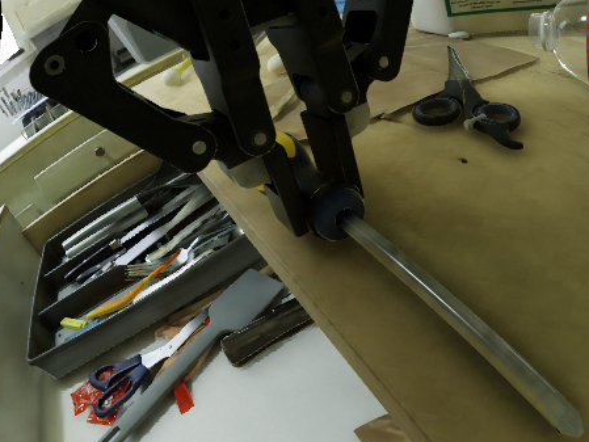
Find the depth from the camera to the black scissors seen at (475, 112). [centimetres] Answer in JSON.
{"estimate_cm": 18.8}
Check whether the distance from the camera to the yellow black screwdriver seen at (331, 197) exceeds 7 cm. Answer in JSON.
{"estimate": true}
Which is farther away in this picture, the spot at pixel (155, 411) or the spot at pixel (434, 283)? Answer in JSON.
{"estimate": "spot at pixel (155, 411)"}
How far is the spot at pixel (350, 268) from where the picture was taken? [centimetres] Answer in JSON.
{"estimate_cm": 13.5}
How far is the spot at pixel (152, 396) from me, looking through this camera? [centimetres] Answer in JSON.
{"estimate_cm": 32.5}
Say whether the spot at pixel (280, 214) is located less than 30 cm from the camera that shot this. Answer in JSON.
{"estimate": true}
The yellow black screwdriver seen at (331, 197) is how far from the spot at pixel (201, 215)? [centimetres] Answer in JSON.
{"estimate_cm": 44.8}
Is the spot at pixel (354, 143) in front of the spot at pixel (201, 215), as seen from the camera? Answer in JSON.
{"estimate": true}
